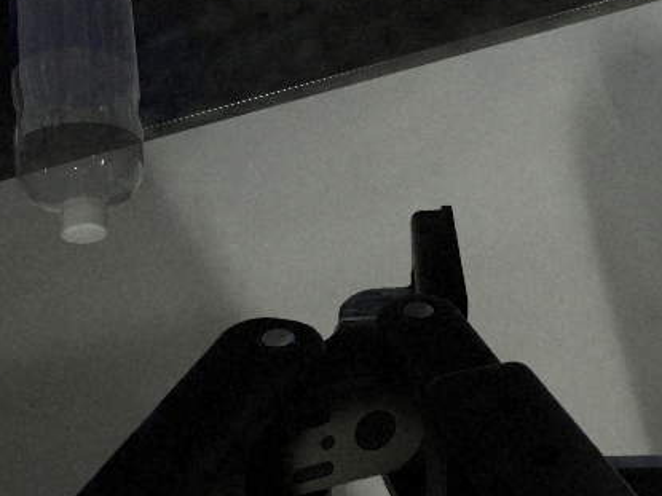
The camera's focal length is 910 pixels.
[request] does the point at (390, 439) exceed 8cm in distance from the camera
Return a boolean.
[reply] true
[request] Is the point at (271, 343) set back farther from the camera than the clear bottle at (69, 86)? Return a boolean.
[reply] false
[request] From where the camera is, is the point at (311, 439) the more distant one compared to the point at (114, 469)? Return a boolean.
[reply] true
[request] how far the clear bottle at (69, 86) from the point at (434, 436)
Measure in centimeters. Round it.
[reply] 41cm
[request] What is the depth value of the point at (434, 436), in centimeters? Round it.
[reply] 10cm
